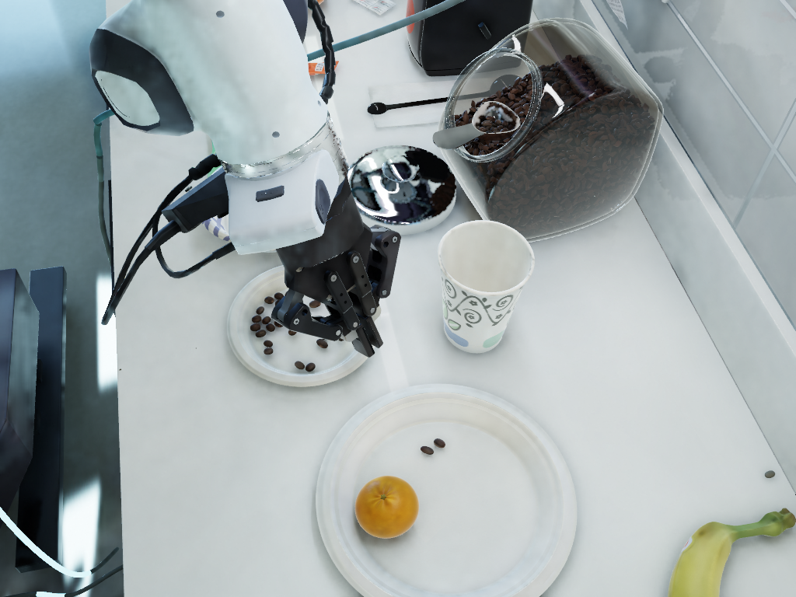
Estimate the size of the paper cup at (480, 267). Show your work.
Real span ≈ 13.0 cm
Edge pixels: (447, 338), (502, 223)
Apparent span = √((502 - 447)² + (338 - 223)²) = 127 px
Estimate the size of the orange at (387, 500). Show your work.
Real span ≈ 5.1 cm
Edge pixels: (387, 475), (387, 538)
Apparent span = 538 - 475 = 63 px
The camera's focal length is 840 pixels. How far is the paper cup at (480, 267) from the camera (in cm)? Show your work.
Depth = focal length × real span / apparent span = 840 × 13.0 / 127 = 86.0 cm
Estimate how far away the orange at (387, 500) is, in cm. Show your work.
Depth = focal length × real span / apparent span = 840 × 5.1 / 63 = 68.0 cm
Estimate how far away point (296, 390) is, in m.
0.81
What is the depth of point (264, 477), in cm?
75.6
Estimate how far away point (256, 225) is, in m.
0.57
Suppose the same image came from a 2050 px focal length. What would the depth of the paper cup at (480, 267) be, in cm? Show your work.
Depth = focal length × real span / apparent span = 2050 × 13.0 / 127 = 209.8 cm
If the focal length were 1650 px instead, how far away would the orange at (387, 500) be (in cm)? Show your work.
Depth = focal length × real span / apparent span = 1650 × 5.1 / 63 = 133.6 cm
